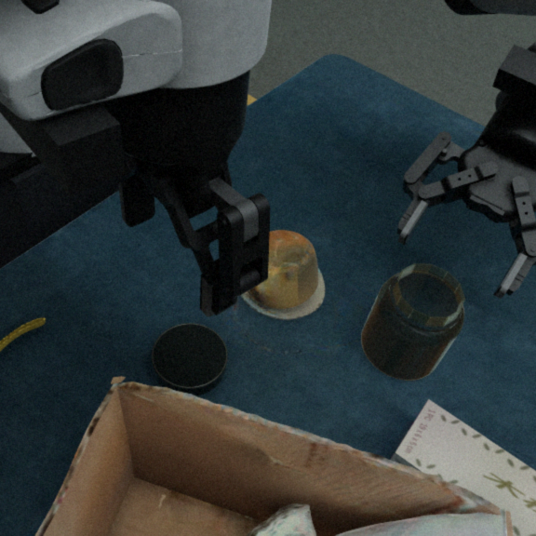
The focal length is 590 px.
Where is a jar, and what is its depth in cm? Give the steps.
Pixel: (426, 305)
Edge pixels: (388, 374), (441, 268)
Span in the image = sqrt((441 - 388)^2 + (374 - 268)^2) = 119 px
True span: about 11.0 cm
Depth = focal length * true span / span in the image = 590 * 11.0 / 119 = 54.5 cm
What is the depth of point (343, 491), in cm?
36.9
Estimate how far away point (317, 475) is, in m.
0.36
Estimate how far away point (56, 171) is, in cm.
23.1
